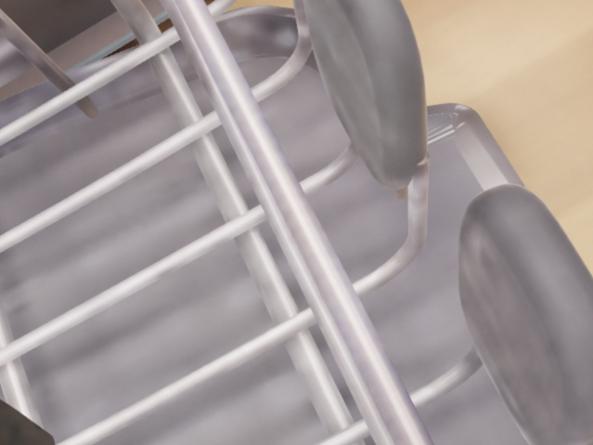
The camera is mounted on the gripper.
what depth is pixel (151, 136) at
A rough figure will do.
32cm or so.
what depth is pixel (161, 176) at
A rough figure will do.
31cm or so.
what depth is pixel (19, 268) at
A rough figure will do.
31cm or so.
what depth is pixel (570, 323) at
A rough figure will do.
14cm or so.
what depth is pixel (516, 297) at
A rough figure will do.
15cm or so.
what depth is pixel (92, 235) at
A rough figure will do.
31cm or so.
